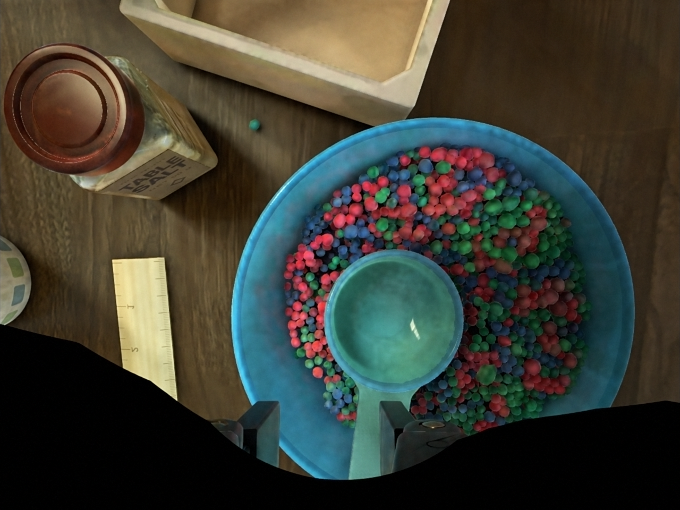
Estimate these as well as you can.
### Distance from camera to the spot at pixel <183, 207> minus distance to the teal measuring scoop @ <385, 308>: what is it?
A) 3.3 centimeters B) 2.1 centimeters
A)

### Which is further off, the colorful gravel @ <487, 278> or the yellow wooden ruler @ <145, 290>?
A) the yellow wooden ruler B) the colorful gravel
A)

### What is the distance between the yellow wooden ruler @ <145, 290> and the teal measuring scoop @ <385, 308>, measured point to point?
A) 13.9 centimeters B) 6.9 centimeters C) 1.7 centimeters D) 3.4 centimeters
A)

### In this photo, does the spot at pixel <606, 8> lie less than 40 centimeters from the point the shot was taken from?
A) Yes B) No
A)

